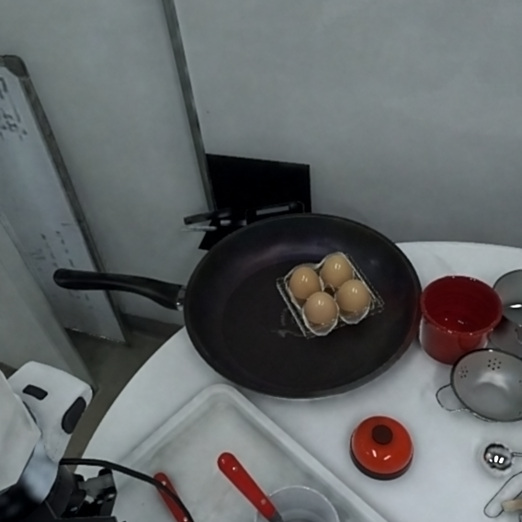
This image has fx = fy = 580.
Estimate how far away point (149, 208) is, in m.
1.298
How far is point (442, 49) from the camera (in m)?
0.792
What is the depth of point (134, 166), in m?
1.213
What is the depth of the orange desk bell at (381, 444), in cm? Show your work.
Actual span: about 7.1 cm
Opposite edges: (381, 415), (381, 480)
Span in the image = 480 - 415 = 65 px
Depth = focal length * actual span / span in the image = 580 * 7.1 / 65 = 63.4 cm
